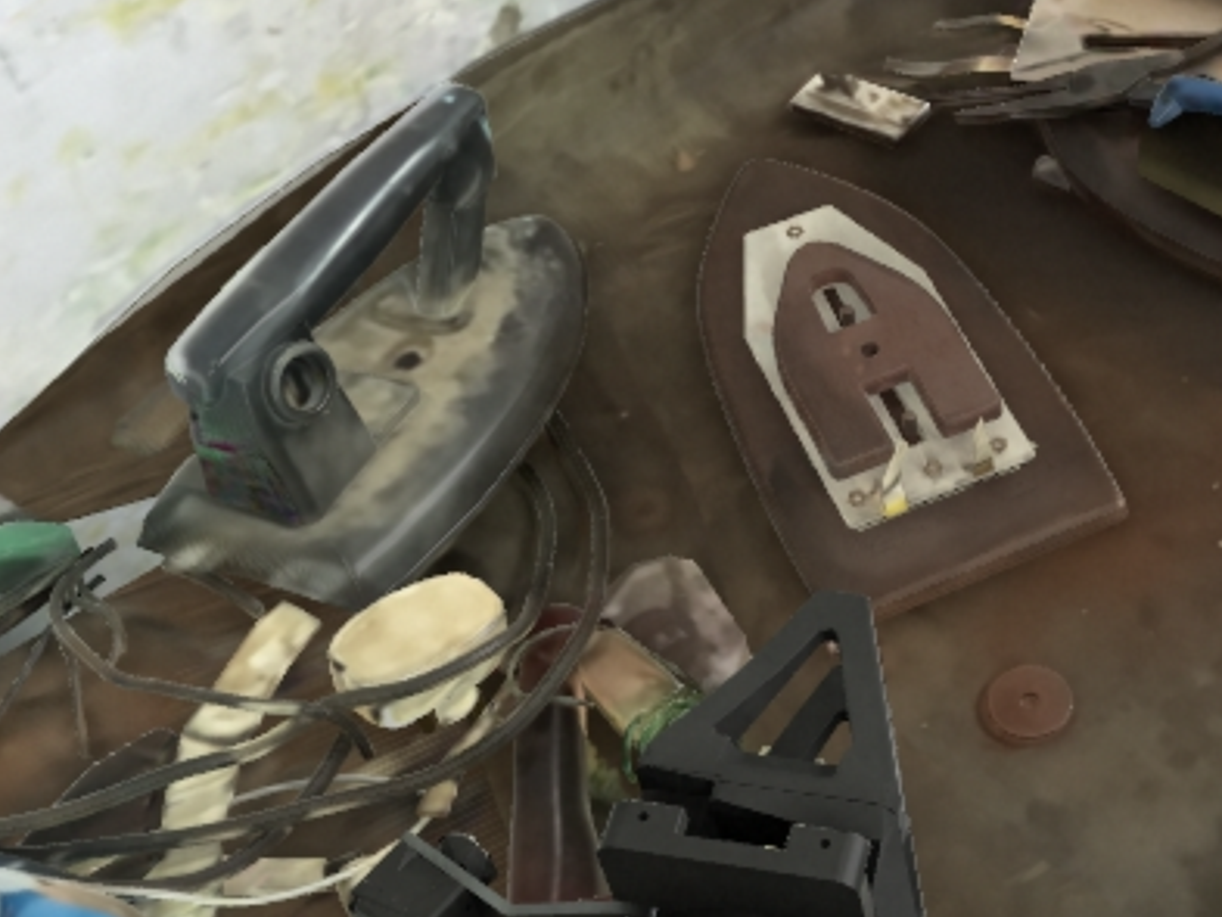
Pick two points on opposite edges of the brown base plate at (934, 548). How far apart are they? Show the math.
Real size ≈ 12.1 cm
Edges: (737, 439), (1000, 307)
Size in pixels = sqrt((1000 - 737)^2 + (439 - 307)^2) = 294 px
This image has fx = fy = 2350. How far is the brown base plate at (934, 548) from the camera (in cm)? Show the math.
Distance = focal length * real size / size in pixels = 2350 * 12.1 / 294 = 96.7 cm
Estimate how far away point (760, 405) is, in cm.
93.2
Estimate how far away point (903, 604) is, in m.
0.869
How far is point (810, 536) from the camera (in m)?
0.888
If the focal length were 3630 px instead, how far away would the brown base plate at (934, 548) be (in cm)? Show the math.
Distance = focal length * real size / size in pixels = 3630 * 12.1 / 294 = 149.4 cm
